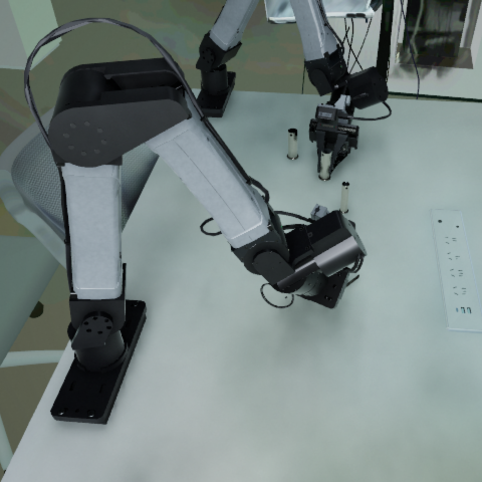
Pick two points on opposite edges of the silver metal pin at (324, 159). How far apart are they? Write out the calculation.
Real size ≈ 6.8 cm
Edge pixels: (324, 148), (324, 180)
Size in pixels = 180 - 148 = 32 px
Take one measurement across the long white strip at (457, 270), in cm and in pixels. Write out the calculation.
Real size ≈ 6.4 cm
Edge pixels: (437, 275), (472, 267)
Size in pixels = √((472 - 437)² + (275 - 267)²) = 36 px
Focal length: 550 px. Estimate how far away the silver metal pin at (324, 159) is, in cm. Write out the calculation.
Depth = focal length × real size / size in pixels = 550 × 6.8 / 32 = 116.9 cm
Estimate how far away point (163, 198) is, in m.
1.079
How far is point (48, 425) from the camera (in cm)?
71.8
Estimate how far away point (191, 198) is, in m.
1.080
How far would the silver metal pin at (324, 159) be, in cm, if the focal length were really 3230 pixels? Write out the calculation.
Depth = focal length × real size / size in pixels = 3230 × 6.8 / 32 = 686.4 cm
